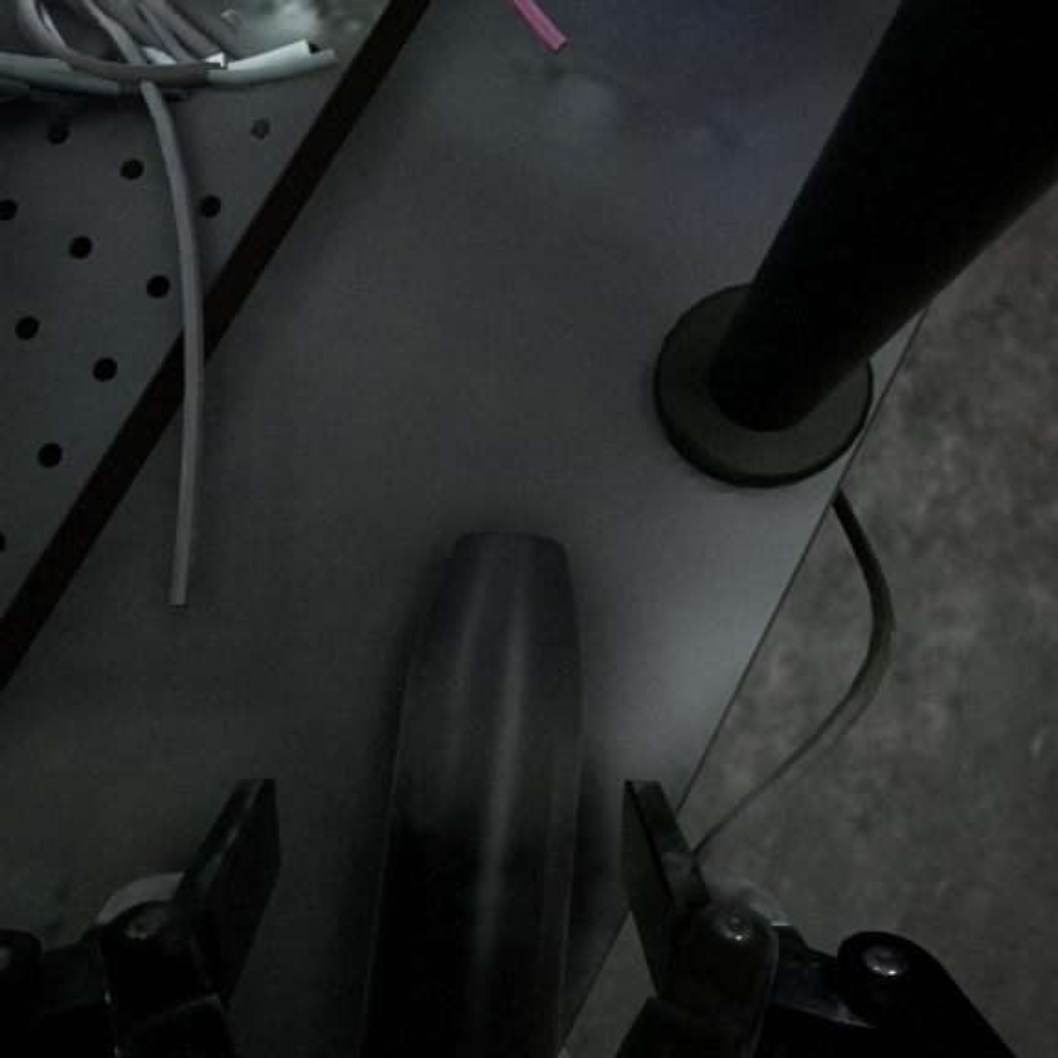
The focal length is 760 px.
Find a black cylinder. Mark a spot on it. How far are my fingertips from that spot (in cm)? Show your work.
Where the fingertips would meet: pixel (448, 802), depth ≈ 16.2 cm
Black cylinder: pixel (500, 687), depth ≈ 14.5 cm
Ahead = object depth - fingertip depth = 14.5 - 16.2 = -1.7 cm
Right of the fingertips ≈ 1.0 cm
Down from the fingertips ≈ -2.8 cm
Straight-line distance = sqrt(ahead^2 + right^2 + down^2) = sqrt((-1.7)^2 + 1.0^2 + (-2.8)^2) = 3.4 cm
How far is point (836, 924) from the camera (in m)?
0.874
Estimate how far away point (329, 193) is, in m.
0.214
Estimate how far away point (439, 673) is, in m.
0.150
